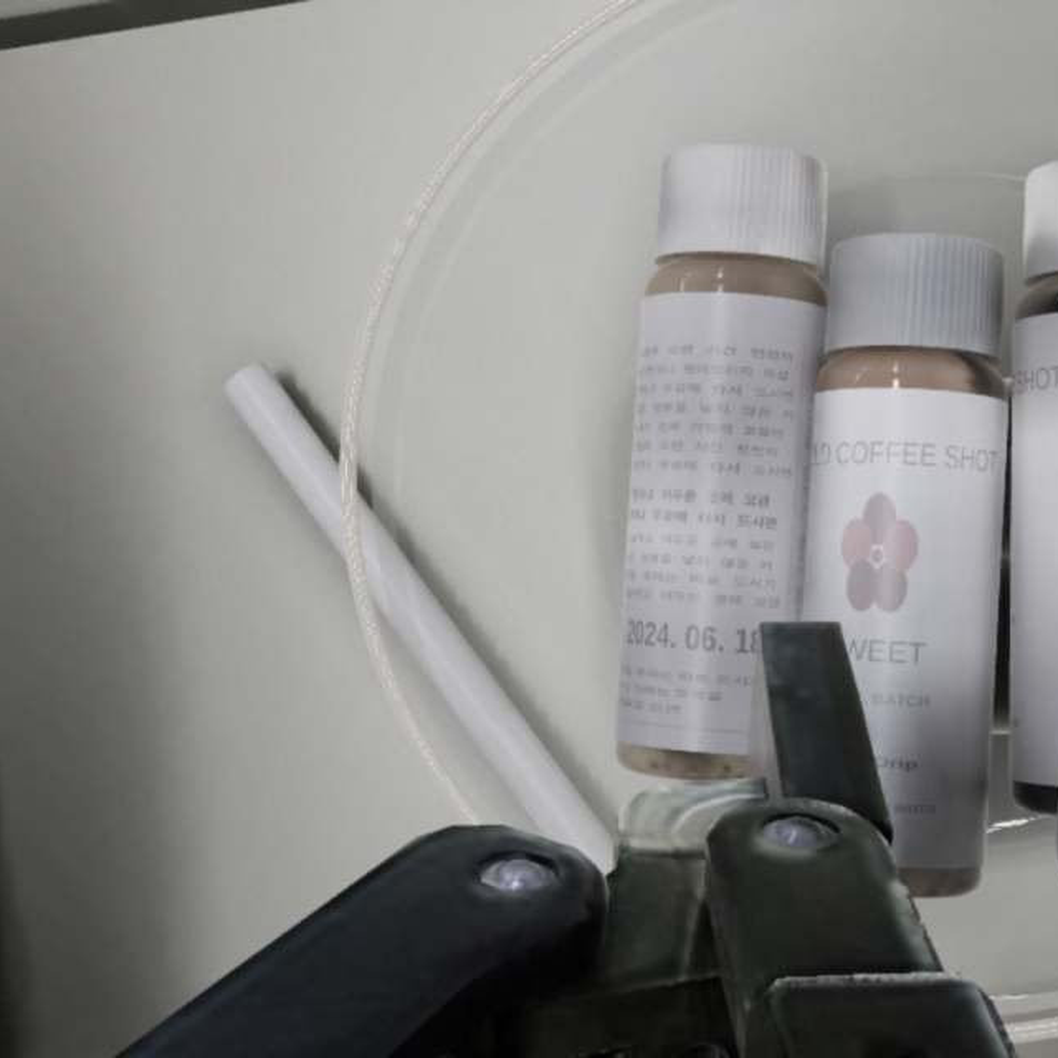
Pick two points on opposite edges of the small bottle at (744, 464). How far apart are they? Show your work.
Real span ~ 2.2 cm
Opposite edges: (631, 457), (809, 468)
Span in pixels = sqrt((809 - 631)**2 + (468 - 457)**2) = 178 px
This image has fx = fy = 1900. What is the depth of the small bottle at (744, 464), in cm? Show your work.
Distance from the camera = focal length * real span / span in pixels = 1900 * 2.2 / 178 = 23.5 cm
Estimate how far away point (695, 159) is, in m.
0.231
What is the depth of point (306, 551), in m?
0.288
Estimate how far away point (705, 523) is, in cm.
22.6
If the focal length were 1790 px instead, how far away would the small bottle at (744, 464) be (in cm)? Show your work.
Distance from the camera = focal length * real span / span in pixels = 1790 * 2.2 / 178 = 22.1 cm
